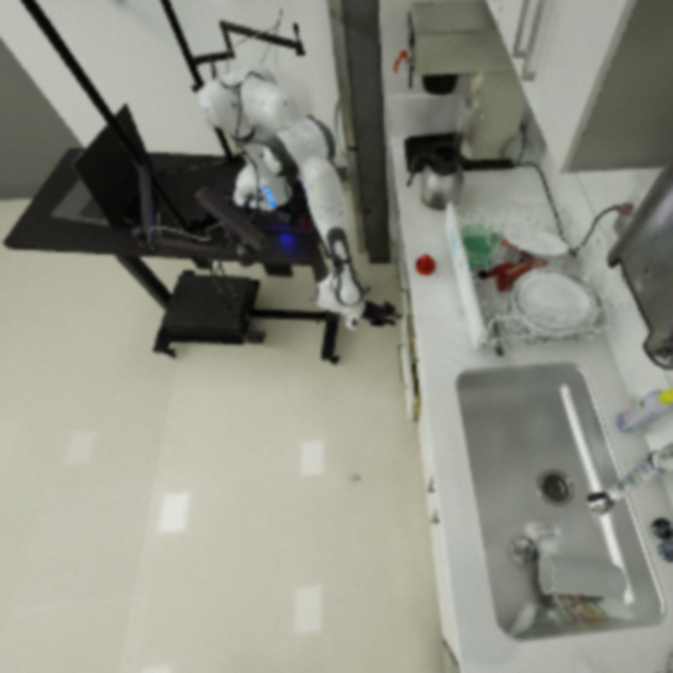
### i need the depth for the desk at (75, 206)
Maybe 1.82 meters.

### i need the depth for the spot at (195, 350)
Maybe 2.38 meters.

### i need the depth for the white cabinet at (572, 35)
Maybe 0.76 meters.

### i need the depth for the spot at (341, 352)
Maybe 2.20 meters.

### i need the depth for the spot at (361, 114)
Maybe 1.88 meters.

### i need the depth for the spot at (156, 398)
Maybe 2.22 meters.

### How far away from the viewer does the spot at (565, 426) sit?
The spot at (565, 426) sits about 1.03 meters away.

